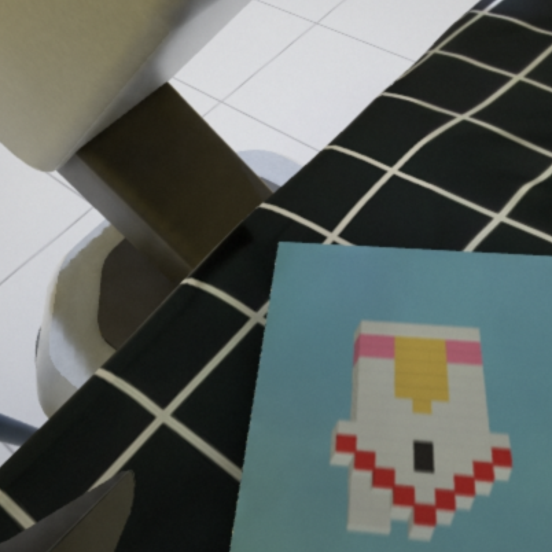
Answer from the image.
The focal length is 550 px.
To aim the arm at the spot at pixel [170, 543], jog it 5.1 cm to the left and 4.3 cm down.
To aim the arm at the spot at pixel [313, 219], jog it 1.2 cm to the left and 3.9 cm up.
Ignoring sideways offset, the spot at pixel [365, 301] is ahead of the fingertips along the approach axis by 4.0 cm.
